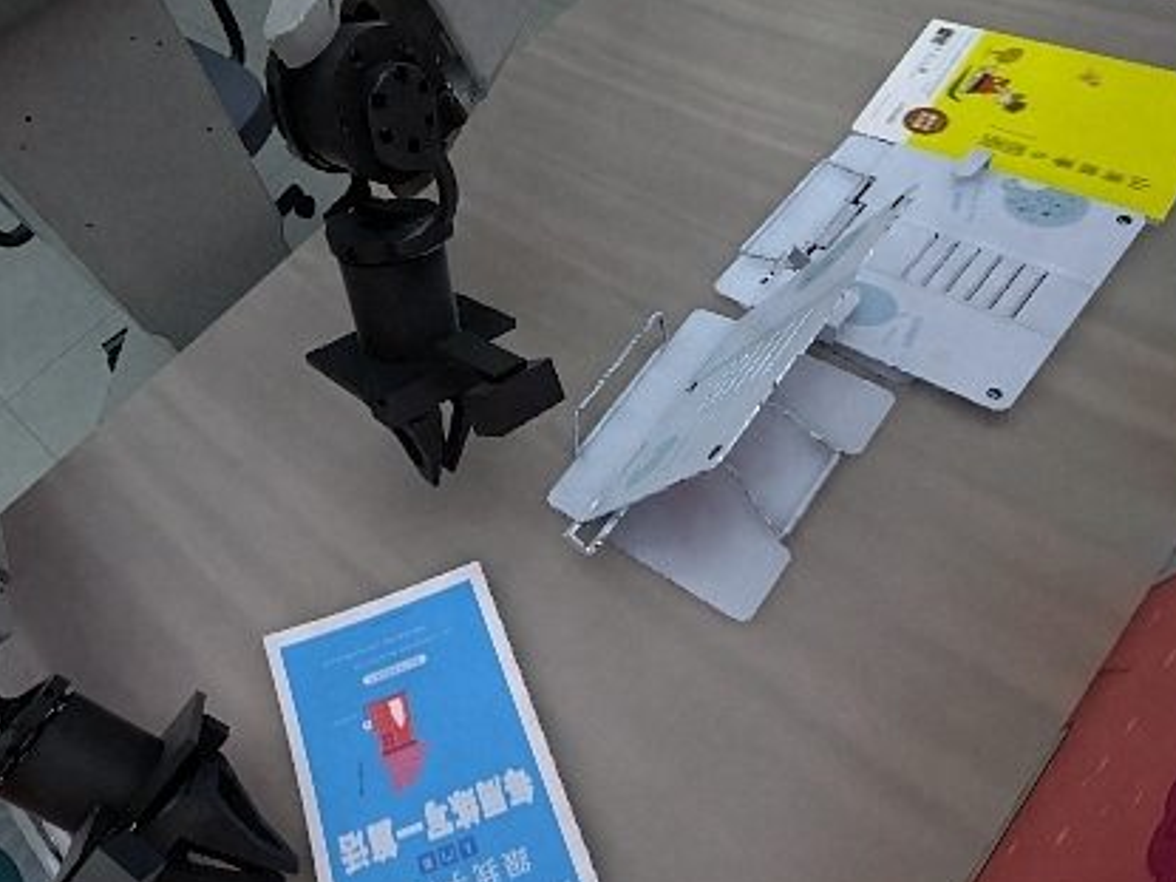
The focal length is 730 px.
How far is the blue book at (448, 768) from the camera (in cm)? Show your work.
Actual size ~ 15.6 cm
Endpoints: (306, 822), (544, 733)
Size in the image = sqrt((544 - 306)**2 + (822 - 733)**2) = 254 px
Distance = focal length * actual size / size in the image = 730 * 15.6 / 254 = 44.8 cm
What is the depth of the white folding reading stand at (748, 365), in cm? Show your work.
Actual size ~ 16.5 cm
Endpoints: (684, 323), (866, 444)
Size in the image = sqrt((866 - 684)**2 + (444 - 323)**2) = 219 px
Distance = focal length * actual size / size in the image = 730 * 16.5 / 219 = 55.0 cm
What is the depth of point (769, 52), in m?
0.703
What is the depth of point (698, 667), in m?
0.466
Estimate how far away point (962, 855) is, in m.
0.399
